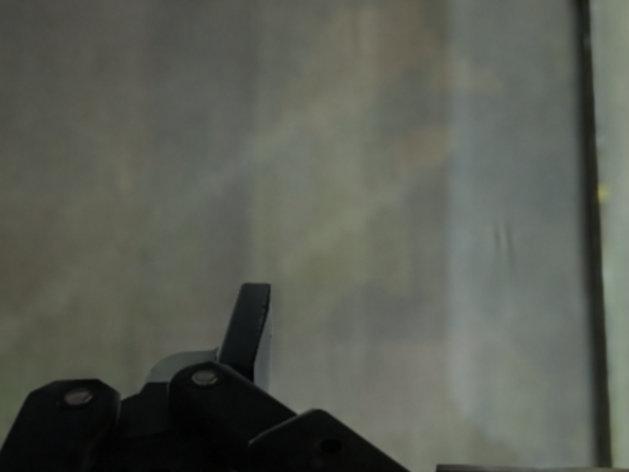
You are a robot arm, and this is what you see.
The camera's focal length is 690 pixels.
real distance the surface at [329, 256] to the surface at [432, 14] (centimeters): 12.2
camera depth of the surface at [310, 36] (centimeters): 28.4
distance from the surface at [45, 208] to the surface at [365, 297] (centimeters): 12.0
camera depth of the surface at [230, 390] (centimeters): 10.9
